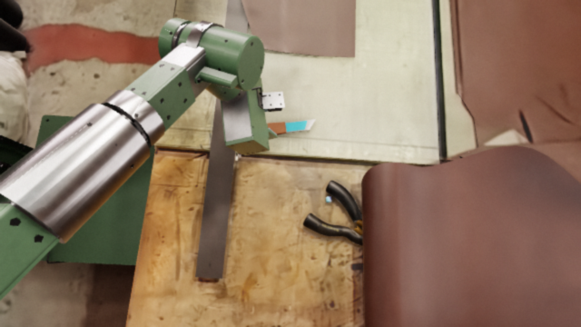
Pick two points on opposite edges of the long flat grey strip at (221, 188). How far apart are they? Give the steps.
Actual size ~ 4.8 cm
Edges: (206, 187), (231, 190)
Size in the image = sqrt((231 - 206)**2 + (190 - 187)**2) = 25 px
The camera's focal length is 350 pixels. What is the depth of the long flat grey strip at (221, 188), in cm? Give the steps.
Distance from the camera = focal length * actual size / size in the image = 350 * 4.8 / 25 = 67.2 cm
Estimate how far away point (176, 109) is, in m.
0.32
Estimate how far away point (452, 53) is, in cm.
74.9
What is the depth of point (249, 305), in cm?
63.2
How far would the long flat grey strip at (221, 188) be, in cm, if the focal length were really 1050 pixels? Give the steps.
Distance from the camera = focal length * actual size / size in the image = 1050 * 4.8 / 25 = 201.6 cm
